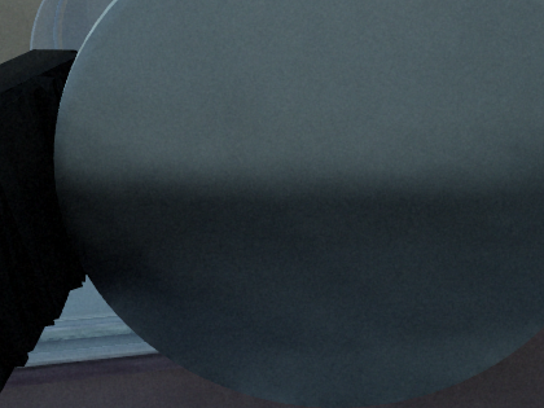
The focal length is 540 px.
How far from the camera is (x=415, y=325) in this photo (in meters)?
0.073

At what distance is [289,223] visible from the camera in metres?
0.067

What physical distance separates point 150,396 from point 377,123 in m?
0.187

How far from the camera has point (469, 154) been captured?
5.9 centimetres

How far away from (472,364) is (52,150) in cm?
6.2

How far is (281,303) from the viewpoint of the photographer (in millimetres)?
73

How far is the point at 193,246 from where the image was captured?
7.0cm

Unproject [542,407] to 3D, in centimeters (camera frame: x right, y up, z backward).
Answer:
(10.8, -8.0, -21.2)

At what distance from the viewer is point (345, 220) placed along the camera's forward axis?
6.5 cm

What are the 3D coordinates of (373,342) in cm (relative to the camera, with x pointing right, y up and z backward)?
(1.4, -1.9, -7.5)

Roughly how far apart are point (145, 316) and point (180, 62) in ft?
0.119

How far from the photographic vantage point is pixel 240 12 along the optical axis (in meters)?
0.055

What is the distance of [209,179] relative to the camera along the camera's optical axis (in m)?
0.065

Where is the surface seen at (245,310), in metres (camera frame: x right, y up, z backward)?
(-0.003, -0.014, -0.074)

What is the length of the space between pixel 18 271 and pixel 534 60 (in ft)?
0.200

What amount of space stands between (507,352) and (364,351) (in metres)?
0.020

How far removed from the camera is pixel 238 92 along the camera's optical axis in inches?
2.32

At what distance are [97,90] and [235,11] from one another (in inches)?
0.71
